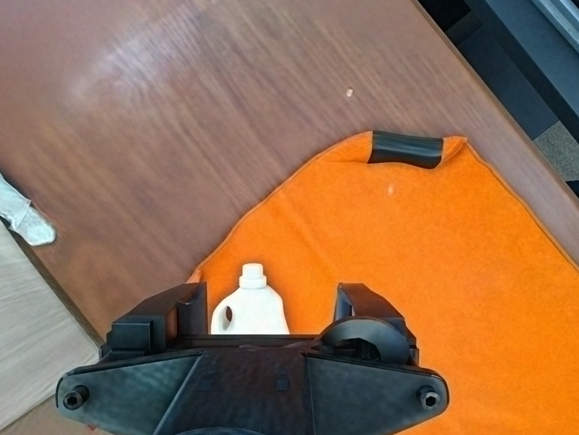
Query: Please report the distance between the lens and the spot at (526, 230). Answer in inches. A rough figure will do. Return JSON.
Result: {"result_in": 10}
Query: Please report the distance between the lens and the spot at (440, 425). Answer in inches. A rough figure will do. Return JSON.
Result: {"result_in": 10}
Query: Please report the distance between the lens and the spot at (523, 17). Answer in inches. A rough figure will do. Return JSON.
Result: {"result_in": 11}
Query: Please report the distance between the lens and the spot at (151, 56). Answer in inches. A rough figure will do. Return JSON.
Result: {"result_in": 10}
Query: Please report the distance between the lens and the spot at (51, 286). Answer in inches. A rough figure will do. Return JSON.
Result: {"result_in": 11}
